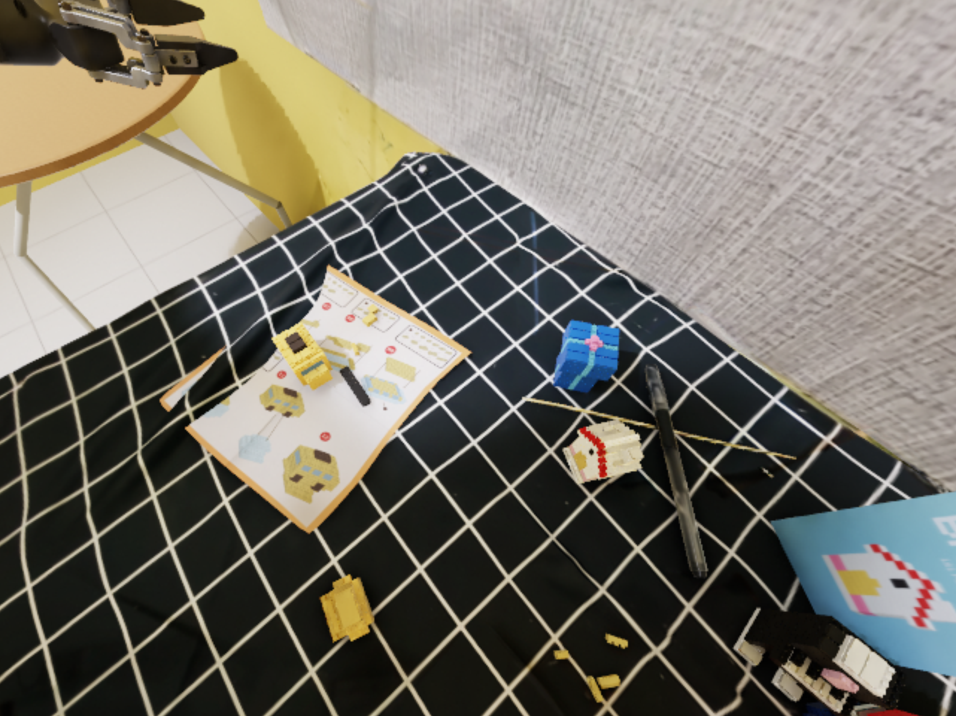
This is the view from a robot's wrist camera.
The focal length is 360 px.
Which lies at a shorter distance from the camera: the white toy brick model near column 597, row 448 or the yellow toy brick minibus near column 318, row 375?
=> The white toy brick model is closer to the camera.
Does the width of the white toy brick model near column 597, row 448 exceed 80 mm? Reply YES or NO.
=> NO.
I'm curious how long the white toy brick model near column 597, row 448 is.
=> I'd guess 51 mm.
